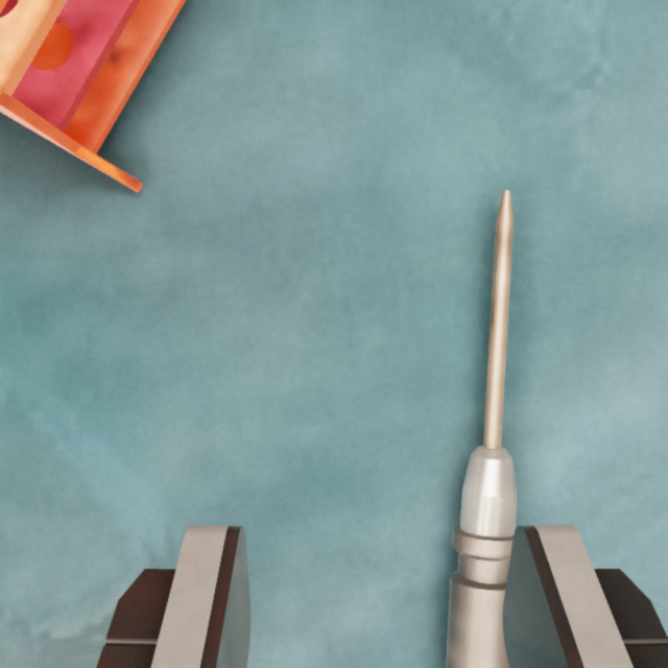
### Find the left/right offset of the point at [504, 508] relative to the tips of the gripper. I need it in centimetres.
3.1 right

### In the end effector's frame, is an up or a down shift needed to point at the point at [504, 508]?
down

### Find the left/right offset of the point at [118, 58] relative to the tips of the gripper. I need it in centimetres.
5.6 left

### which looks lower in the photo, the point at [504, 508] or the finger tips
the finger tips

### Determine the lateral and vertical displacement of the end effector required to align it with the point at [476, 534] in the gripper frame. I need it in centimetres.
2.5 right / 4.5 down

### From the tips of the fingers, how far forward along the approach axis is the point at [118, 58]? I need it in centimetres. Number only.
12.1

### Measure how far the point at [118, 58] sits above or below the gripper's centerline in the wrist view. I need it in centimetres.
4.4 up

